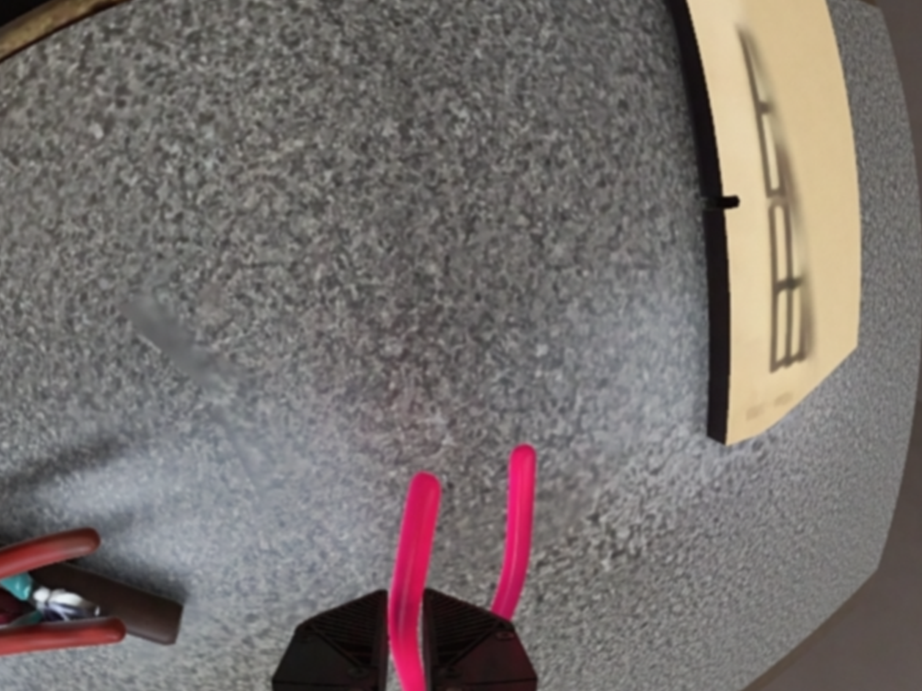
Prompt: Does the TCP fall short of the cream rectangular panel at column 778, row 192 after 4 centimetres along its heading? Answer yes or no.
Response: Yes

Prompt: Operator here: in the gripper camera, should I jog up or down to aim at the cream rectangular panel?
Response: Up

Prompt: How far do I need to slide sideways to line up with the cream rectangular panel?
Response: Right 24.0 centimetres

